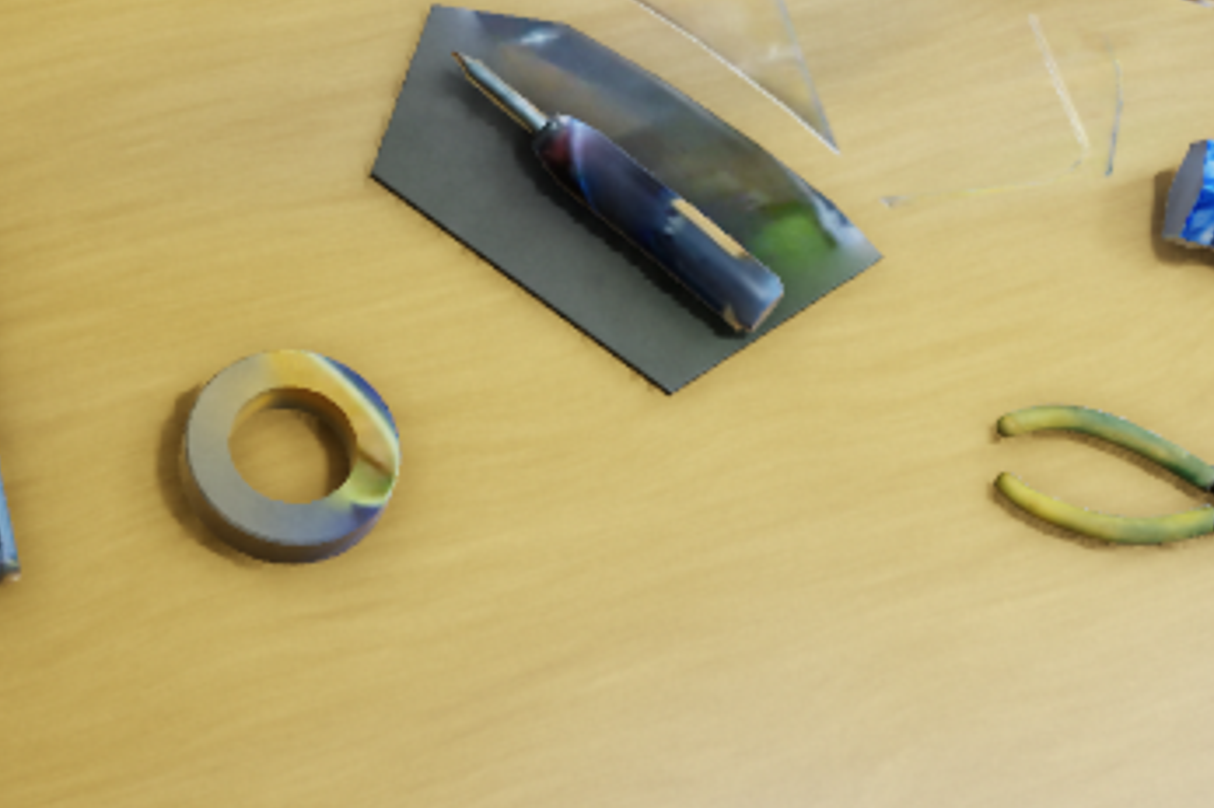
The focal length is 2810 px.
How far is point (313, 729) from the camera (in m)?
0.797
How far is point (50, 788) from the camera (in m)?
0.777
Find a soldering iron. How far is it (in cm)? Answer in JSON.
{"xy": [662, 236], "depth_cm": 87.3}
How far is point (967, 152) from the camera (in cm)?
93.3
